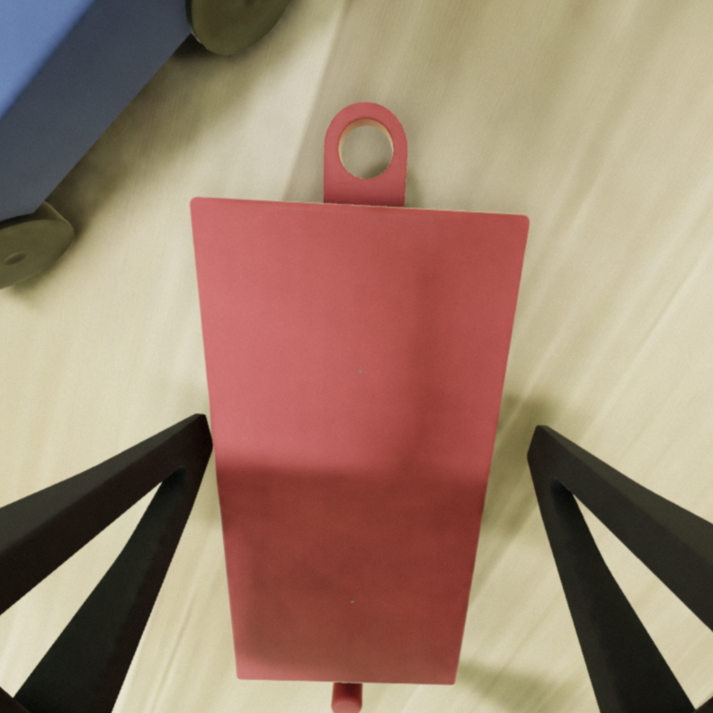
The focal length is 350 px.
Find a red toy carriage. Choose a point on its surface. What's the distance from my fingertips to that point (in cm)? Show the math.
Where the fingertips would meet: pixel (371, 437), depth ≈ 10.8 cm
Red toy carriage: pixel (316, 476), depth ≈ 9.1 cm
Ahead = object depth - fingertip depth = 9.1 - 10.8 = -1.7 cm
Right of the fingertips ≈ -1.4 cm
Down from the fingertips ≈ 0.6 cm
Distance = √(ahead² + right² + down²) = √((-1.7)² + (-1.4)² + 0.6²) = 2.3 cm
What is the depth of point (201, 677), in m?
0.179
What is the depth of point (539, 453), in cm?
10.3
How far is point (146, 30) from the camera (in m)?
0.075
